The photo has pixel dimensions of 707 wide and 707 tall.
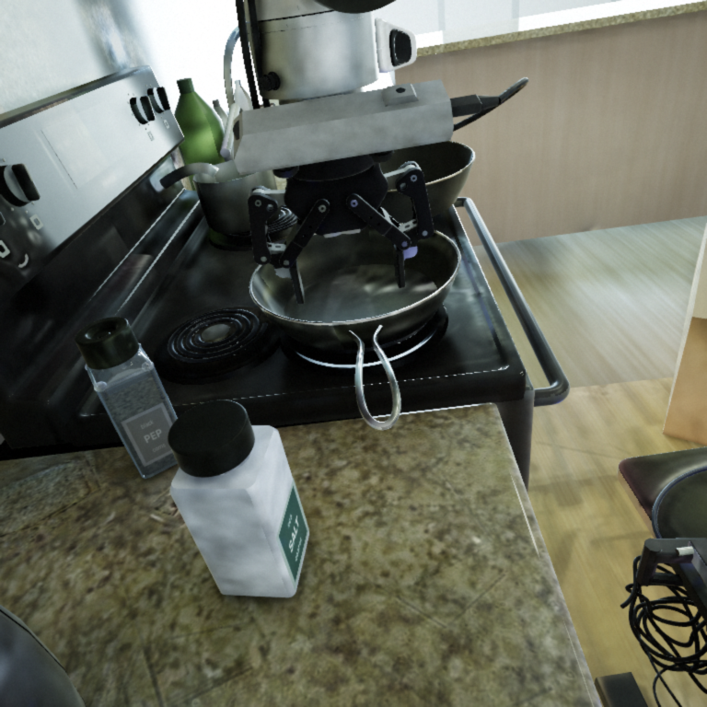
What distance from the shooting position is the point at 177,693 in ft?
1.285

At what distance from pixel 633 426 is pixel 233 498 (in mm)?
1677

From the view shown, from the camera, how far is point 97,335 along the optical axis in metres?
0.518

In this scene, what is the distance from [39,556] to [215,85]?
176.5 cm

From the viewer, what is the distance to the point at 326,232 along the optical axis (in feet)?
1.438

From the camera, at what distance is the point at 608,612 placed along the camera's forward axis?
49.30 inches

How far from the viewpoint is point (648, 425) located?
5.609 ft

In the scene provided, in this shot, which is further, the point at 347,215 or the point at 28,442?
the point at 28,442

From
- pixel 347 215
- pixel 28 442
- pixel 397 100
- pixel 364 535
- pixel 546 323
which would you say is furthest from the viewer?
pixel 546 323

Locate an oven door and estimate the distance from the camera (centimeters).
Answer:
[520, 419], 62.8 centimeters

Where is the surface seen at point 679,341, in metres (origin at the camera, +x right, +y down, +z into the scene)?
(1.252, -0.044, 2.033)

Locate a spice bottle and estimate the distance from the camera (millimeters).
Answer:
[128,401], 527 millimeters

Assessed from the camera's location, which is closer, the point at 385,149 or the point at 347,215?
the point at 385,149

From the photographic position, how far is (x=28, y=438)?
25.27 inches

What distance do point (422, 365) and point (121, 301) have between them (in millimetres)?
477

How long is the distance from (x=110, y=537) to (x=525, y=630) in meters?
0.390

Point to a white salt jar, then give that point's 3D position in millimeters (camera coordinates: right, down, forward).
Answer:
[268, 518], at (-62, 120, 386)

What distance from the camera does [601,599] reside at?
1279 millimetres

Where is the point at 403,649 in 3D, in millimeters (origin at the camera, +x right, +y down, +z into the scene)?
(37, 220, 394)

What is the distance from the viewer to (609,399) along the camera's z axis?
72.23 inches
